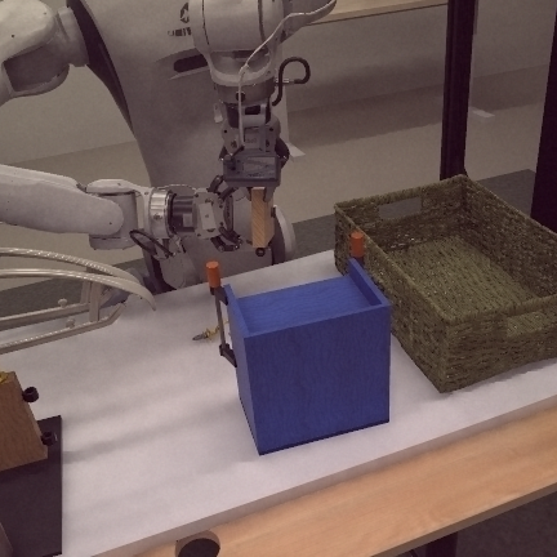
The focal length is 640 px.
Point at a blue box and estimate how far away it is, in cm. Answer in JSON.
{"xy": [311, 384], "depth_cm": 74.8}
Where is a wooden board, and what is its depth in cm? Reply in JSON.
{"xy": [264, 209], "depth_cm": 91.3}
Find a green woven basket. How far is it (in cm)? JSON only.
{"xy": [427, 347], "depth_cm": 85.6}
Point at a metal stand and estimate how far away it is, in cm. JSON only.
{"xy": [17, 504], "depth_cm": 74.0}
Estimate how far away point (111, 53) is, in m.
1.018
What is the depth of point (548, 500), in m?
1.457
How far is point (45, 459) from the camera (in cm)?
79.7
